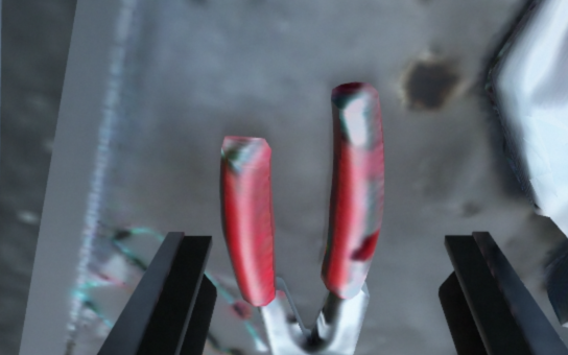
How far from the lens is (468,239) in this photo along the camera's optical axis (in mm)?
146

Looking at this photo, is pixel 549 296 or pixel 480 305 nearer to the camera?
pixel 480 305

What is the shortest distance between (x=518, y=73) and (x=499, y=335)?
6.3cm

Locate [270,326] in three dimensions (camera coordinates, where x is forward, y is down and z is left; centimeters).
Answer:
(21.0, 5.6, 0.5)

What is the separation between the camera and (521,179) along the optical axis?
16.1 centimetres

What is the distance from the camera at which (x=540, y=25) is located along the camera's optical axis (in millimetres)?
126

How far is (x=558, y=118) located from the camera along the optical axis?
0.120 meters

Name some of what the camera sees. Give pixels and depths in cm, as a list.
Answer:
- red handled tin snips (246, 221): 16.0 cm

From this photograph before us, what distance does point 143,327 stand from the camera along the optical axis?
11.8cm

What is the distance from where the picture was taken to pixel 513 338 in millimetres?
112

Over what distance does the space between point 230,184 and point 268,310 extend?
0.224ft

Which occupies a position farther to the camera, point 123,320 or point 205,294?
point 205,294

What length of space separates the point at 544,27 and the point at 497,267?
0.058m

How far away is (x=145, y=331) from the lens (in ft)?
0.387

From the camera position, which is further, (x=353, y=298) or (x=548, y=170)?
(x=353, y=298)

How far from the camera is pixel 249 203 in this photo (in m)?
0.156

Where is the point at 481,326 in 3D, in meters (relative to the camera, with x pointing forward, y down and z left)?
(0.116, 0.031, -0.042)
